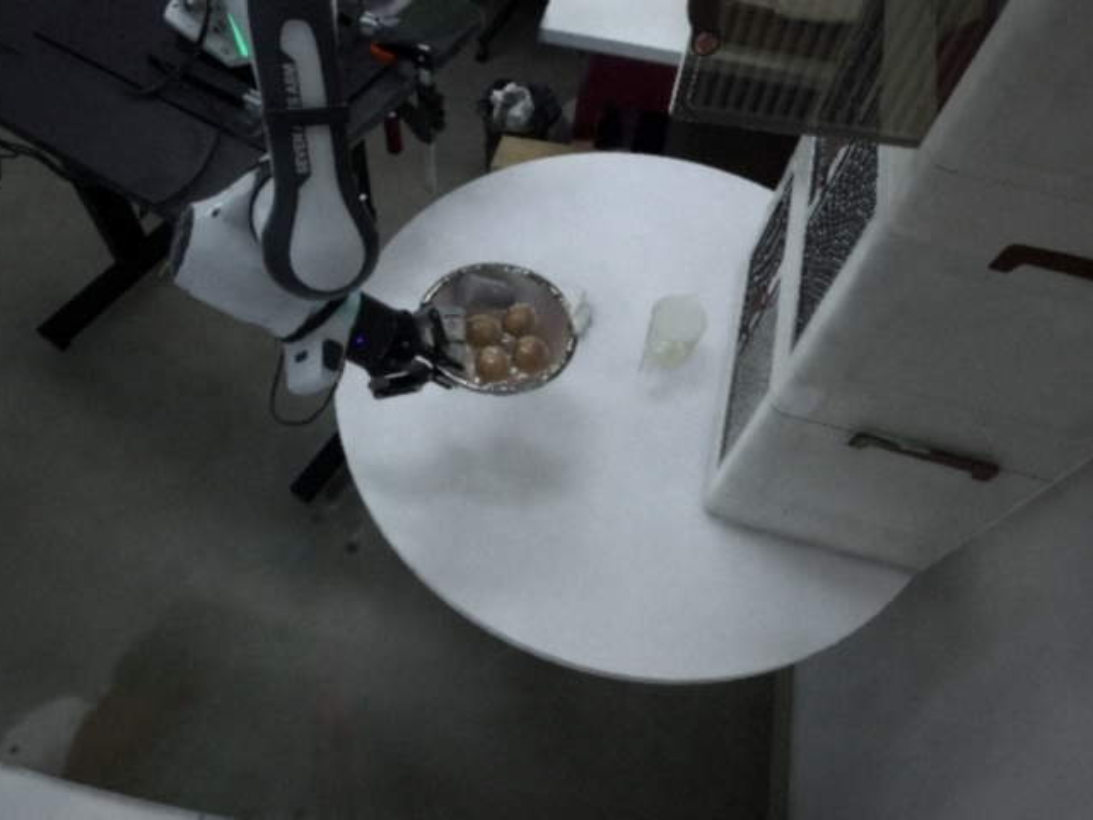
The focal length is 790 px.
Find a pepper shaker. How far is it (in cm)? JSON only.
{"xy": [487, 291], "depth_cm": 98.3}
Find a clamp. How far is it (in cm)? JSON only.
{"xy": [429, 123], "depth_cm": 120.9}
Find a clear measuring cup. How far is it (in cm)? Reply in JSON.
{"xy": [673, 342], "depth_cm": 110.0}
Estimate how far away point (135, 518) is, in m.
1.796
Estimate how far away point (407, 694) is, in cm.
163.0
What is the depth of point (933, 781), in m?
1.016
